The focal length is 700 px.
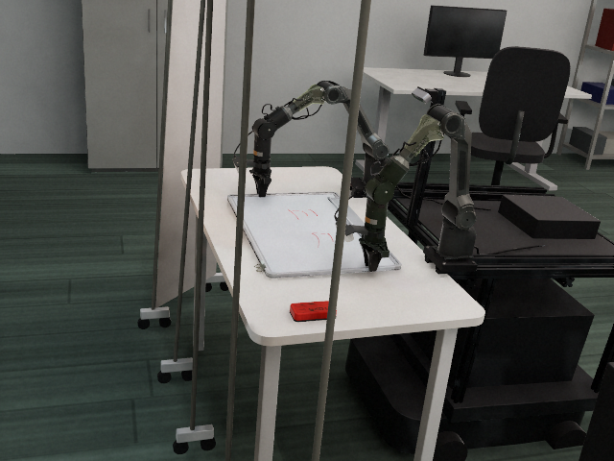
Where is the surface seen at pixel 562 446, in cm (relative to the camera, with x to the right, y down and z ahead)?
(90.8, 76.4, 249.4)

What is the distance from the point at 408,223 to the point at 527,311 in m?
0.515

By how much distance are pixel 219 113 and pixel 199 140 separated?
18.1cm

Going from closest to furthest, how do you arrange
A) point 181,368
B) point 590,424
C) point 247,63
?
point 247,63 < point 590,424 < point 181,368

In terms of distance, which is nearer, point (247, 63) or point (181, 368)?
point (247, 63)

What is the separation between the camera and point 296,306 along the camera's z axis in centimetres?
170.5

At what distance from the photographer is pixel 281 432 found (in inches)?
96.45

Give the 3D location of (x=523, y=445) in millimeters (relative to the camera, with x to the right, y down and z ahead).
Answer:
(769, 762, 2497)

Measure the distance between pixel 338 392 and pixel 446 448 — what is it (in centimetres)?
51.1

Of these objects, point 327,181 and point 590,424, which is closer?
point 590,424

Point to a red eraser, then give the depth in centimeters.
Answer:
[298, 310], 168.8 centimeters

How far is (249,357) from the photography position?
286.0 cm

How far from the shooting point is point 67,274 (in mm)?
3388

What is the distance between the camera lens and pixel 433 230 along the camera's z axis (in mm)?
2310

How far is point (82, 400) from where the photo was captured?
251.9cm

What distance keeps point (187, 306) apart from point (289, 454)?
1.055m

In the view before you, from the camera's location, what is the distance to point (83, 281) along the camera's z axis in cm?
333.1

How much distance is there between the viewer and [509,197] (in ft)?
8.291
